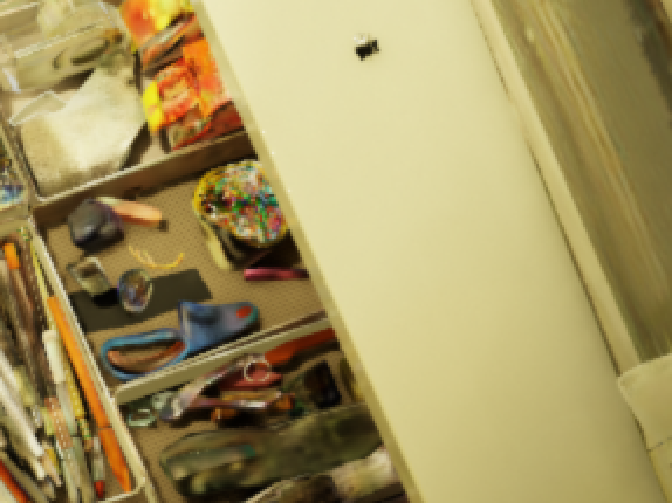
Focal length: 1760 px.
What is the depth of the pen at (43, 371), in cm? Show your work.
True size ~ 19.3 cm
Edges: (6, 246), (78, 486)
Size in pixels = sqrt((78 - 6)**2 + (486 - 246)**2) = 251 px
Distance from the camera = focal length * true size / size in pixels = 1760 * 19.3 / 251 = 135.3 cm
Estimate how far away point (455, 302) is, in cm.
118.1
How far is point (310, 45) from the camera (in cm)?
121.1
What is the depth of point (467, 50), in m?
1.229
